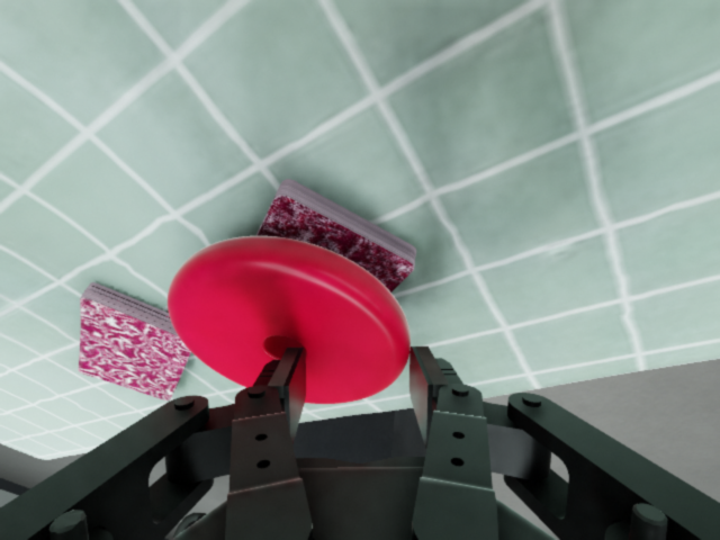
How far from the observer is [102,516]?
0.074m

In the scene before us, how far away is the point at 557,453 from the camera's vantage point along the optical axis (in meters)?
0.089

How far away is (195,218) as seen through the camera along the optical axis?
155 millimetres

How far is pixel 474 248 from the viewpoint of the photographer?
14.6cm

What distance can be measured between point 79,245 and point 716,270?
0.261m

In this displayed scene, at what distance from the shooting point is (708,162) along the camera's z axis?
11.3 centimetres

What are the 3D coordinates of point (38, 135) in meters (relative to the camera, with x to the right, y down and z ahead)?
(-0.113, -0.047, 0.135)

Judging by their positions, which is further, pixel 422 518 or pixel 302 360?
pixel 302 360

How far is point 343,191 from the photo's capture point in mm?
137

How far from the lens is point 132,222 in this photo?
0.161m

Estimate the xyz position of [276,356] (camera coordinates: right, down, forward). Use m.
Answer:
(-0.035, 0.036, 0.159)

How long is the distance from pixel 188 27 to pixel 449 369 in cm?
13.5

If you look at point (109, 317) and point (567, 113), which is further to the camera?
point (109, 317)

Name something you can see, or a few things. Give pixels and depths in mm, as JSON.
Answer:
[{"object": "red round disc", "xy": [323, 314], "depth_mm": 133}]

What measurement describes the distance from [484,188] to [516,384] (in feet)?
0.398

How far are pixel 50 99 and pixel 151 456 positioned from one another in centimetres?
11.9

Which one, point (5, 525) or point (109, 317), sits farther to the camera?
point (109, 317)

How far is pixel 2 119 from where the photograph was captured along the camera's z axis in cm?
13.1
